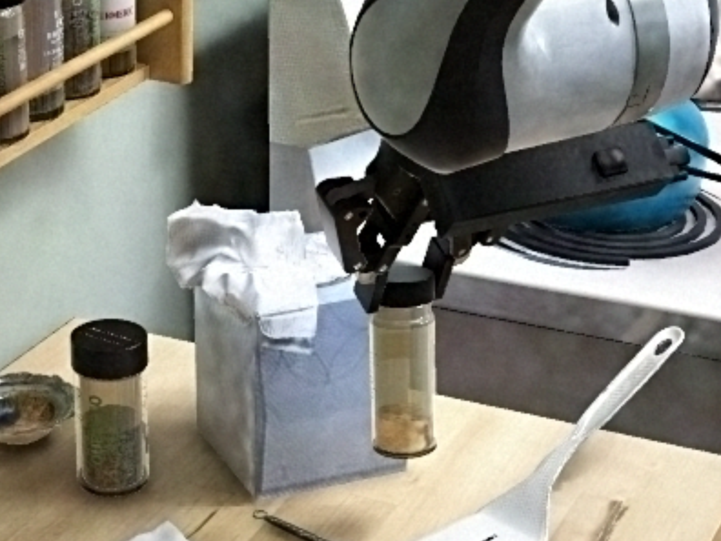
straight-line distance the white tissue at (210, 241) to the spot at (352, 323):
0.12 meters
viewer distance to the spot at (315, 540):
1.23 meters
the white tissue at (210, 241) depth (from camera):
1.31 meters
